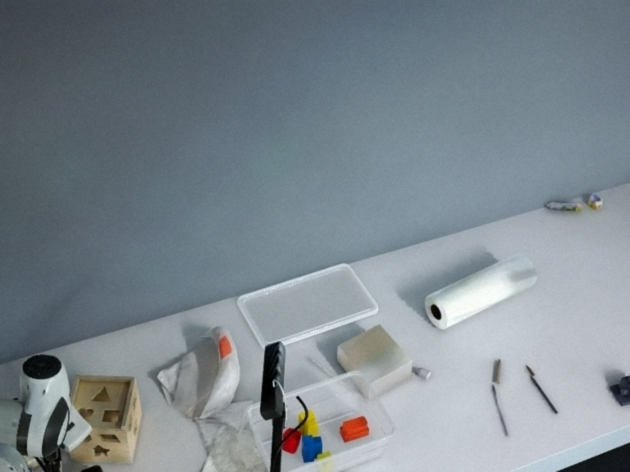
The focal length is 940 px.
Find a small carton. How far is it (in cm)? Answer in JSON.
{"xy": [382, 376], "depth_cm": 229.1}
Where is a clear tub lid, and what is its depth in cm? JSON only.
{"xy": [304, 302], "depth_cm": 254.5}
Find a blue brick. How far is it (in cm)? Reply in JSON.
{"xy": [308, 450], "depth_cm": 214.2}
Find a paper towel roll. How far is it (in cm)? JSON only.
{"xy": [447, 308], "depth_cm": 243.0}
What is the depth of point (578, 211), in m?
2.86
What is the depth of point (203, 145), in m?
2.18
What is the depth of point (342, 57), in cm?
217.9
